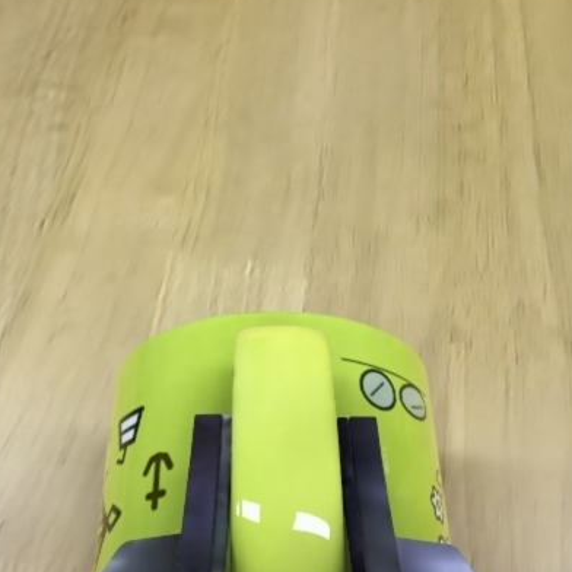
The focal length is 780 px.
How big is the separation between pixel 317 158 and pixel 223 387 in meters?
0.154

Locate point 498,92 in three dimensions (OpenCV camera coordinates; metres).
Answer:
(0.085, -0.077, 0.317)

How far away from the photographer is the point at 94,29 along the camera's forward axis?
33.7 cm

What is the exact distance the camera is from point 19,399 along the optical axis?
0.255 m

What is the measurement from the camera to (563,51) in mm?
327

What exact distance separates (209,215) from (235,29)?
95mm

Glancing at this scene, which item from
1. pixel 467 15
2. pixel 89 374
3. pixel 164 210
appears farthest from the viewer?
pixel 467 15

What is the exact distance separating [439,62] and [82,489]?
0.218m

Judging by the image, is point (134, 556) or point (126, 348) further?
point (126, 348)

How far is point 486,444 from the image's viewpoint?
24.7cm

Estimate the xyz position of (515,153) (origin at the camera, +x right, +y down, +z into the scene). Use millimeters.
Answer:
(88, -50, 302)

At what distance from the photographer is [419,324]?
0.267 m

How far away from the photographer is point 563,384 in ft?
0.840

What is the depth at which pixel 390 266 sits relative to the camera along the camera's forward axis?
27.8 cm

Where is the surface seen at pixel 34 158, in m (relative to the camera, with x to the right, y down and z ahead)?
(-0.098, -0.050, 0.304)

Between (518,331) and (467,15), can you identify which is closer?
(518,331)

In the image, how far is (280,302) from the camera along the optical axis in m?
0.272

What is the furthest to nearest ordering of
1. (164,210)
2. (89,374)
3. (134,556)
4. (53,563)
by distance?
1. (164,210)
2. (89,374)
3. (53,563)
4. (134,556)

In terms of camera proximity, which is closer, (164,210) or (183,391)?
(183,391)

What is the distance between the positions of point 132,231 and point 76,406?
2.73 inches

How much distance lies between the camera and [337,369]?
17.1 cm

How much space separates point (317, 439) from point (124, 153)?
0.684ft

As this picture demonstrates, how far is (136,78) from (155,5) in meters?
0.043
